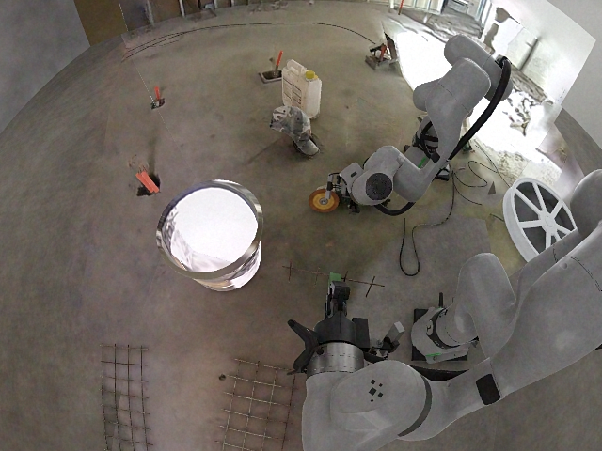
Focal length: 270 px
1. Could you estimate how far the shiny bucket at (198,240) is from the camera (inches)?
36.5
2. Pixel (502,92) and pixel (543,242): which of them is farther from the lens?
pixel (543,242)
3. What's the camera-distance offset of pixel (426,150) beyond pixel (419,389) (inches)?
29.7
